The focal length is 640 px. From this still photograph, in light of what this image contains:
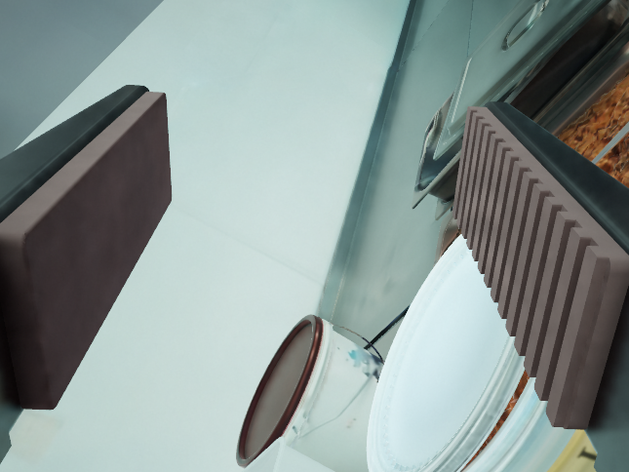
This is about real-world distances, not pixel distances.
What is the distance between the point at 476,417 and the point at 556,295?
0.42m

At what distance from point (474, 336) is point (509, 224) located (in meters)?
0.49

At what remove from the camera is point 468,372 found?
53.0 cm

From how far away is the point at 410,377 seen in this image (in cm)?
65.4

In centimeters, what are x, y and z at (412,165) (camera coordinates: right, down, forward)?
(29.5, -21.3, 194.1)

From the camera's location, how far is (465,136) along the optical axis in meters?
0.11

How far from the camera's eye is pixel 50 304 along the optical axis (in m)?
0.06

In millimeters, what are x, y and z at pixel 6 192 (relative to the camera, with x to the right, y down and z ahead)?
(-29, -4, 61)

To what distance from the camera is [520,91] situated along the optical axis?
3.507 ft

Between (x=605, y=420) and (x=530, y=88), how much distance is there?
1111 mm

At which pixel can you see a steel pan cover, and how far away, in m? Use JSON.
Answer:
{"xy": [500, 70], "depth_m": 1.150}

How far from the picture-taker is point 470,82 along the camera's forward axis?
1290mm

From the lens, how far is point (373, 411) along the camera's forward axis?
67.8cm

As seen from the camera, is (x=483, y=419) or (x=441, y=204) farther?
(x=441, y=204)

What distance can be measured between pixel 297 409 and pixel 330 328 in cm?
16.2

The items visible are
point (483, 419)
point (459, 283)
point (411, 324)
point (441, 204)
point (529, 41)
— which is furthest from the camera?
point (441, 204)

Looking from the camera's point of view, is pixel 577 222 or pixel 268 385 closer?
pixel 577 222

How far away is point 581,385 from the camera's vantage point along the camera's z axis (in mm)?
61
